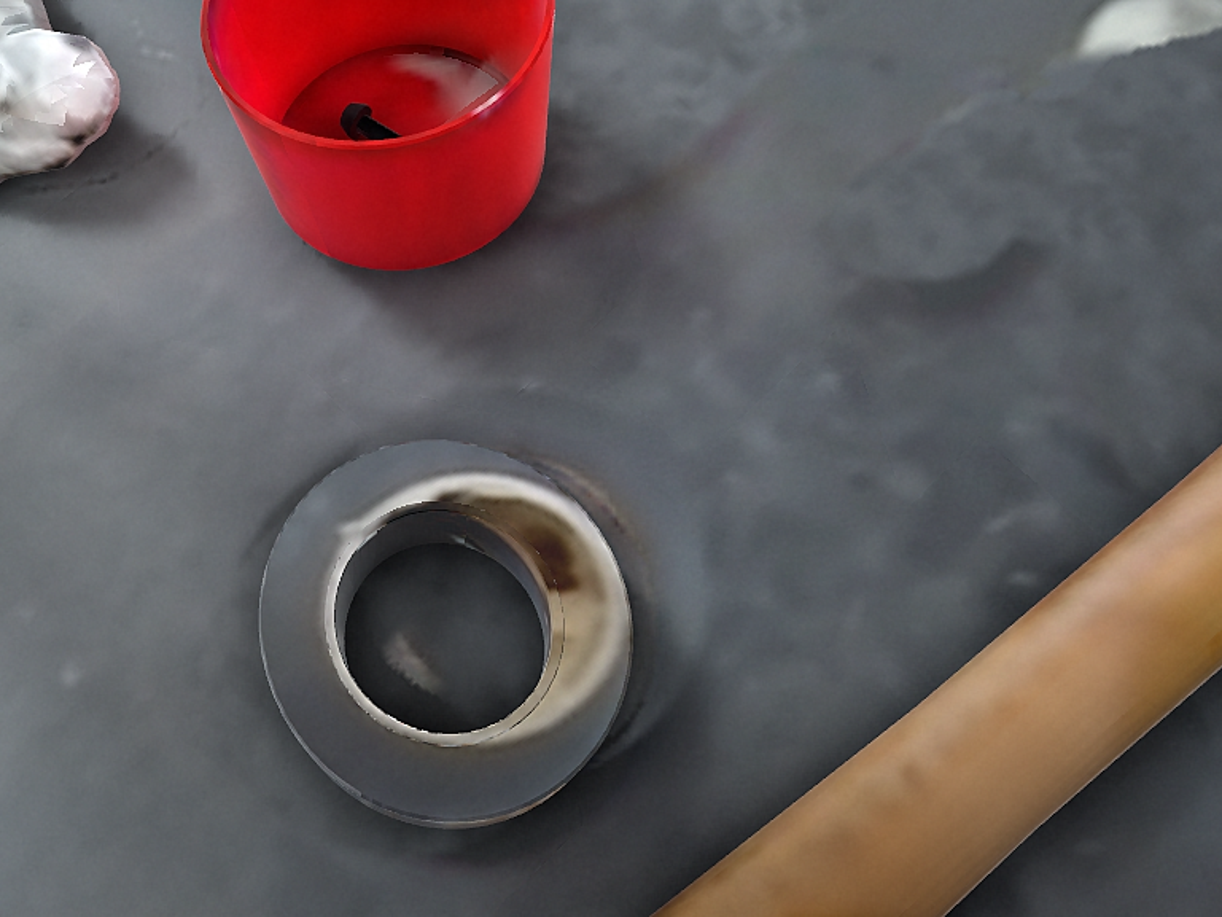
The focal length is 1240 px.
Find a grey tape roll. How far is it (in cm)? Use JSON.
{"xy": [315, 558], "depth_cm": 19.7}
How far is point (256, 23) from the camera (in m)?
0.223
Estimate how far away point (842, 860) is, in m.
0.175
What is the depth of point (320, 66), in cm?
24.5
